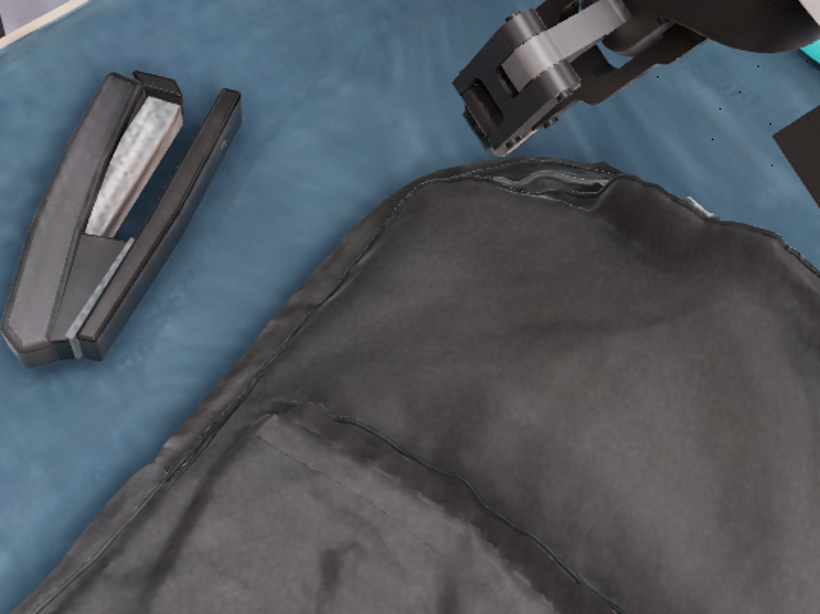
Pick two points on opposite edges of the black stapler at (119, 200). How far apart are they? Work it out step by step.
Real size: about 12.6 cm
Endpoints: (32, 368), (179, 86)
Apparent size = sqrt((179 - 32)^2 + (368 - 86)^2) = 318 px
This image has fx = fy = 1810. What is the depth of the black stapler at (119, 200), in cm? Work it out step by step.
Distance from the camera = focal length * real size / apparent size = 1810 * 12.6 / 318 = 71.7 cm
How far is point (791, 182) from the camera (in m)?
0.80
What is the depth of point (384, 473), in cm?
66.8
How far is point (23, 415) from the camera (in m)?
0.70
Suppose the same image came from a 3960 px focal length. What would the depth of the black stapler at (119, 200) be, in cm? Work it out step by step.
Distance from the camera = focal length * real size / apparent size = 3960 * 12.6 / 318 = 156.9 cm
